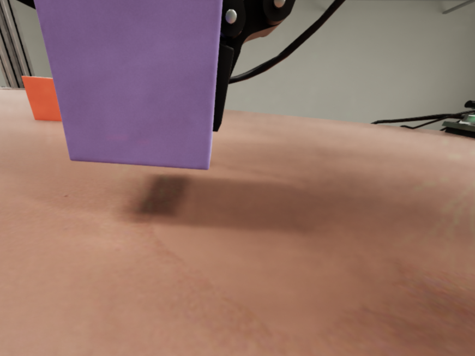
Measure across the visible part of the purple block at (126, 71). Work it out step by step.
True size ≈ 5.9 cm
Edge pixels: (50, 66), (216, 79)
Apparent size = √((216 − 50)² + (79 − 66)²) = 167 px
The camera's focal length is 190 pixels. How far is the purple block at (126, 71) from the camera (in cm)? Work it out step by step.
Depth = focal length × true size ÷ apparent size = 190 × 5.9 ÷ 167 = 6.7 cm
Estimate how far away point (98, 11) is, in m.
0.062
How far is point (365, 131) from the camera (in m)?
0.468
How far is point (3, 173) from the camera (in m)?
0.136
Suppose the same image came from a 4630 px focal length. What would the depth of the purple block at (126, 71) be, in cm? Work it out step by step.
Depth = focal length × true size ÷ apparent size = 4630 × 5.9 ÷ 167 = 163.6 cm
